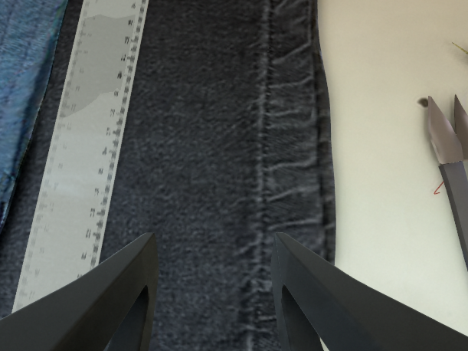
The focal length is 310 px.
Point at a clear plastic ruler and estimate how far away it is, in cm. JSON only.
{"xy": [90, 152], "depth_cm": 15.0}
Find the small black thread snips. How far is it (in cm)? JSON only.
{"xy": [466, 142], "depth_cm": 16.0}
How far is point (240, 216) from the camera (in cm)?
14.9
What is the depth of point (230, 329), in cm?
14.1
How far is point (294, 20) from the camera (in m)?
0.167
